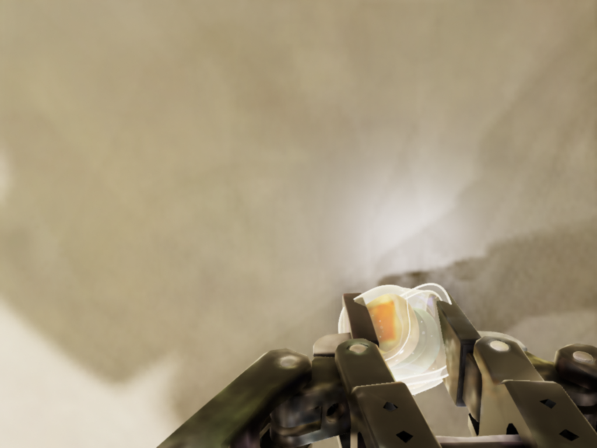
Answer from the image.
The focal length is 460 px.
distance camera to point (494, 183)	16.9 centimeters
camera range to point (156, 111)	16.3 centimeters
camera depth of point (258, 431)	10.0 centimeters
